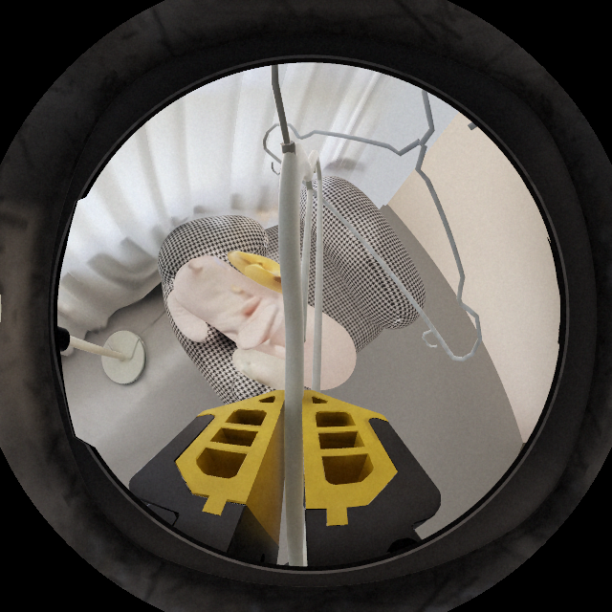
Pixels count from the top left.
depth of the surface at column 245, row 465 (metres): 0.041
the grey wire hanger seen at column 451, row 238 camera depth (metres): 0.182
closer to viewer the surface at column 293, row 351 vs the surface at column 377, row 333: surface at column 293, row 351
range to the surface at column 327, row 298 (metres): 1.037
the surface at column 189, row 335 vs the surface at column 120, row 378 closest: surface at column 189, row 335
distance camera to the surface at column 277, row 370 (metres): 0.679
